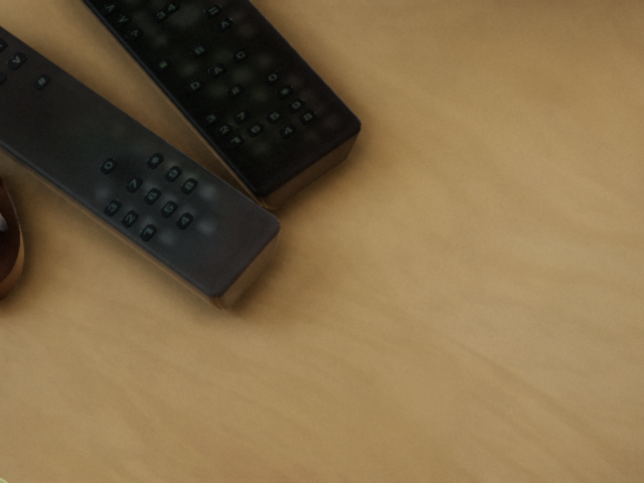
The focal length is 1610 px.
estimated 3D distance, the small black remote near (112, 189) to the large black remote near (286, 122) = 79 millimeters
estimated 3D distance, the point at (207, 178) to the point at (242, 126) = 30 millimeters
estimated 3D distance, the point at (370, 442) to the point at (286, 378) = 43 millimeters
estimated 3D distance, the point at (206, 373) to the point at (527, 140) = 177 millimeters
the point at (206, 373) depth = 646 millimeters
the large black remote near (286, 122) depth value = 672 millimeters
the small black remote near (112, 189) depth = 650 millimeters
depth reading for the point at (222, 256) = 638 millimeters
